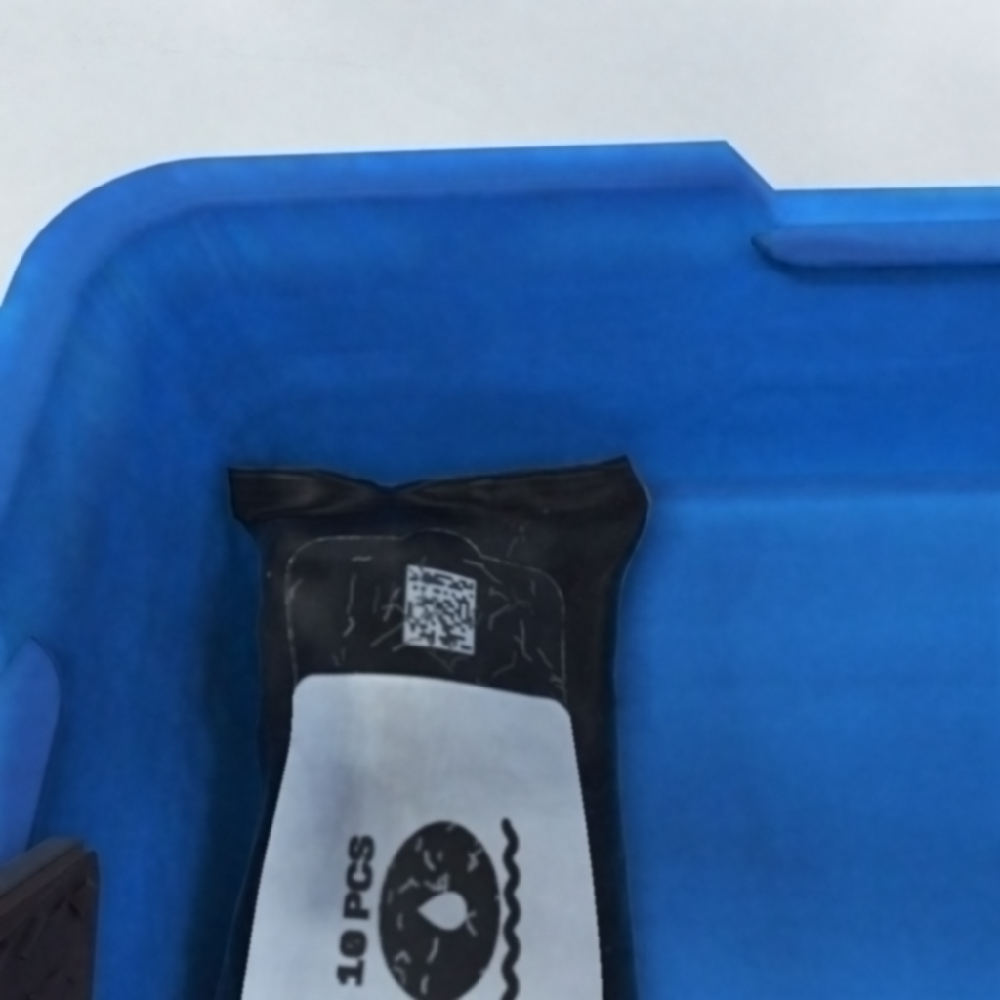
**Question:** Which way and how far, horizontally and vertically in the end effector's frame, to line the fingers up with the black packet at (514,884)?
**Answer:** Left by 0.6 centimetres, then down by 1.1 centimetres.

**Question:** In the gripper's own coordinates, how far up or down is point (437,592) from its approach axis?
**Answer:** Up by 3.3 centimetres.

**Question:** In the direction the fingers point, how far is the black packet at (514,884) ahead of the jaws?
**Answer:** 3.7 centimetres.

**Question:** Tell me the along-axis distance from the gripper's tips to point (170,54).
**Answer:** 17.2 centimetres.

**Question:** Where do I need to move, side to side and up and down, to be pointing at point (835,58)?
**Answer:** Right by 11.5 centimetres, then up by 22.1 centimetres.

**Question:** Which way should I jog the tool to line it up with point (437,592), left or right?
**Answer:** Left.

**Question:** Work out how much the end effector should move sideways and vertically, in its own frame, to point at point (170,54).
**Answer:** Left by 12.8 centimetres, then up by 22.1 centimetres.

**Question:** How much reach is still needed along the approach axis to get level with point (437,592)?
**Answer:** 4.9 centimetres.

